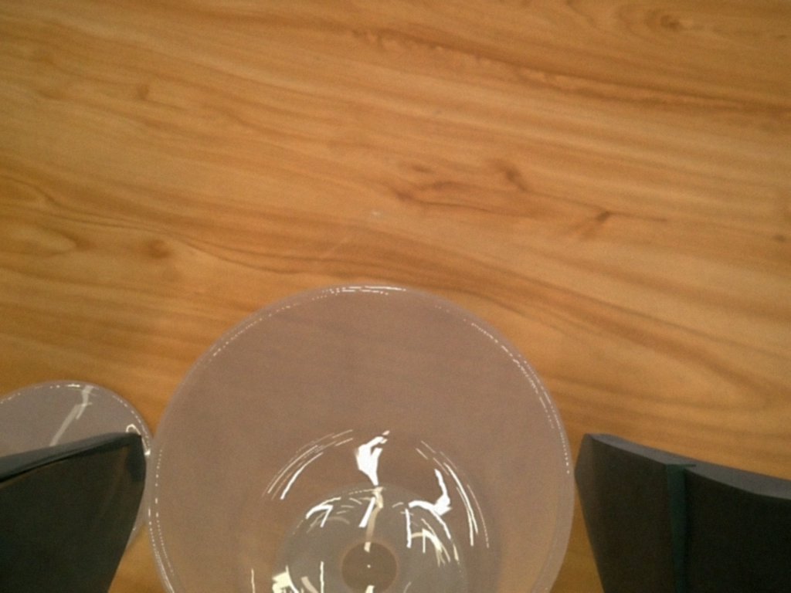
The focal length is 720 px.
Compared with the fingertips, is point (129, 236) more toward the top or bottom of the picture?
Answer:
Point (129, 236) is closer to the top edge than the fingertips.
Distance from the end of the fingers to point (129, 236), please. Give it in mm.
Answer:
It's 171 millimeters.
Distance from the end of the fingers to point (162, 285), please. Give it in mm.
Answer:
It's 149 millimeters.
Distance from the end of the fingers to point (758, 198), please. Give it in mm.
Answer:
It's 222 millimeters.
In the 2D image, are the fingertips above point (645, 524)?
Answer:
Yes.
